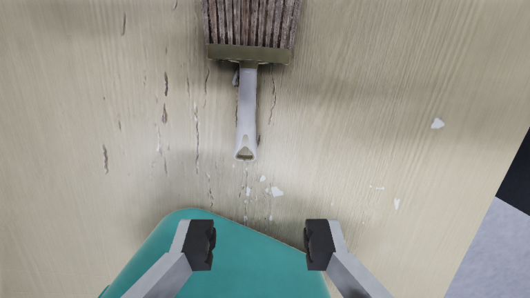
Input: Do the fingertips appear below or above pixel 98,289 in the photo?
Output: Above.
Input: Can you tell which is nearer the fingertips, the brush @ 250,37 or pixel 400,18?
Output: The brush.
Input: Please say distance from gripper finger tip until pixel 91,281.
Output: 352 millimetres.
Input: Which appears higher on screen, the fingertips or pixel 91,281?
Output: The fingertips.
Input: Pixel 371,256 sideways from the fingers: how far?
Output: Right: 149 millimetres.
